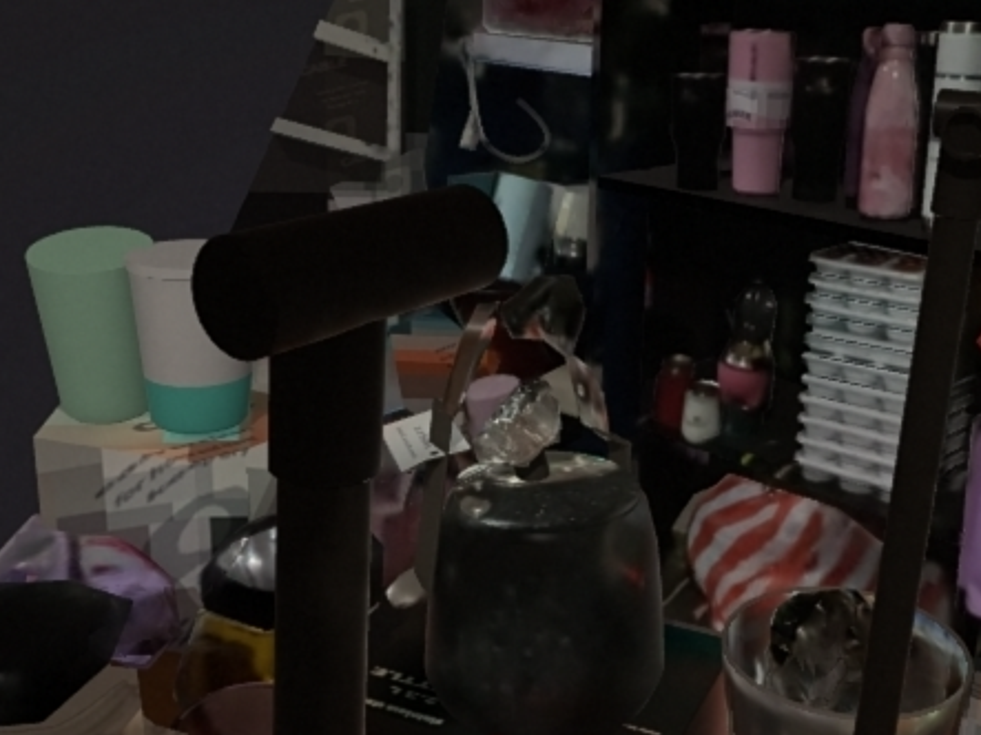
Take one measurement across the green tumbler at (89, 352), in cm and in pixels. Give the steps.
Actual span ≈ 15.0 cm
Edges: (89, 228), (89, 422)
Span in the image = 422 - 228 = 194 px
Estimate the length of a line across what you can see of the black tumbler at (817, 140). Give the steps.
Actual span ≈ 20.7 cm
Edges: (815, 201), (822, 58)
Span in the image = √((822 - 815)² + (201 - 58)²) = 143 px
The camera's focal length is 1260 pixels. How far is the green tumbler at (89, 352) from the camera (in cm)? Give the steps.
Depth = focal length · actual span / span in the image = 1260 · 15.0 / 194 = 97.4 cm
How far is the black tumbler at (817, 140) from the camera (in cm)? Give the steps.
Depth = focal length · actual span / span in the image = 1260 · 20.7 / 143 = 182.4 cm
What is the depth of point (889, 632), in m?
0.397
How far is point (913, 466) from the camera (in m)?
0.382
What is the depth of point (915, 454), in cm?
38.1
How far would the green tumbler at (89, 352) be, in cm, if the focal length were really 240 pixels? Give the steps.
Depth = focal length · actual span / span in the image = 240 · 15.0 / 194 = 18.6 cm
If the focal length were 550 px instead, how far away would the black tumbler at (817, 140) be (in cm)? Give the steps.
Depth = focal length · actual span / span in the image = 550 · 20.7 / 143 = 79.6 cm
